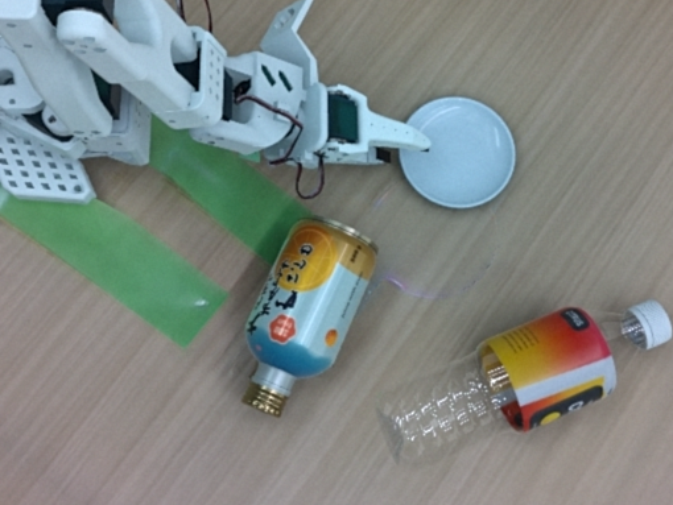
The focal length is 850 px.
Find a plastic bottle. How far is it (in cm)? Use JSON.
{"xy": [591, 364], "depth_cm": 56.3}
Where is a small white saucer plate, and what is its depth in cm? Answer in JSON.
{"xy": [484, 141], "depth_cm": 66.6}
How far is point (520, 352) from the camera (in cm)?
56.3
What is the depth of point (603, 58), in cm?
70.4
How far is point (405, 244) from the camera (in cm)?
64.0
